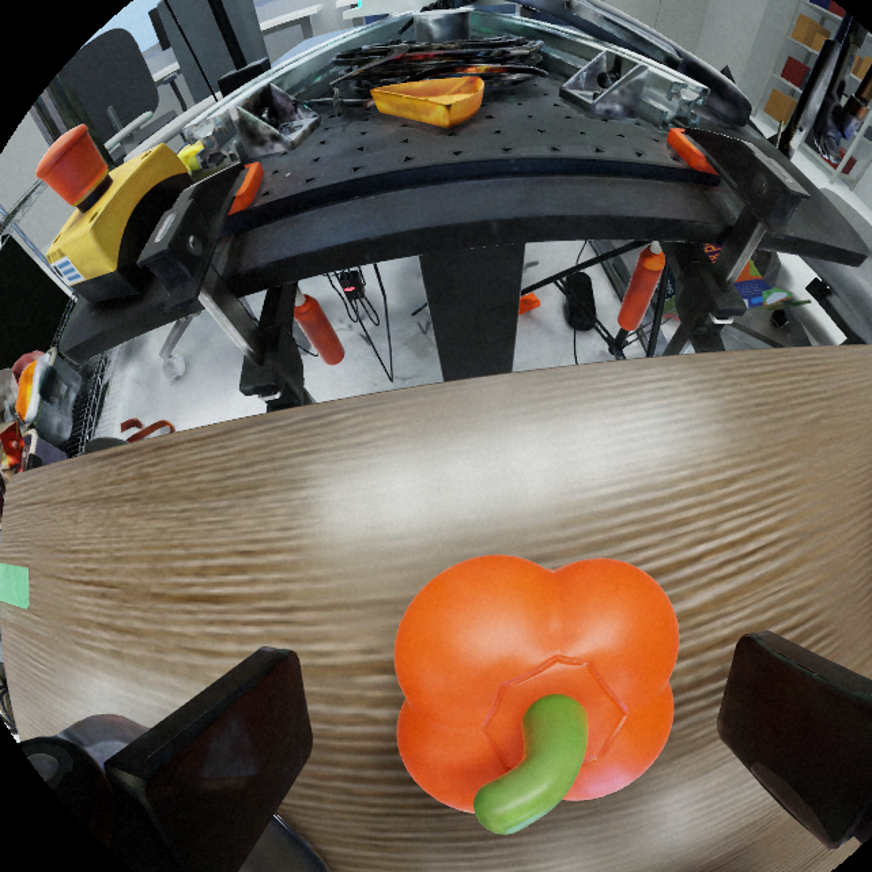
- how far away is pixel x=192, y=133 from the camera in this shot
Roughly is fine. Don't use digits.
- Six inches
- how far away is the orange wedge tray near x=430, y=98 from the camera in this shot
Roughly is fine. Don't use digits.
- Seven inches
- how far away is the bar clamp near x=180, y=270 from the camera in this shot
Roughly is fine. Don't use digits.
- Four inches
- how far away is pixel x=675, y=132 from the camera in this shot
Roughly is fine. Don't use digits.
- Six inches
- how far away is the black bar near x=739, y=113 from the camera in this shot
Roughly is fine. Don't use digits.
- Eight inches
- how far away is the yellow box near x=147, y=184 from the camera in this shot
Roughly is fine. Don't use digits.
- Five inches
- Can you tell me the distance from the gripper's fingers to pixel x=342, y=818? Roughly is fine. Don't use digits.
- Four inches
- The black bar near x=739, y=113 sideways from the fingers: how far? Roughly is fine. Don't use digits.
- Right by nine inches
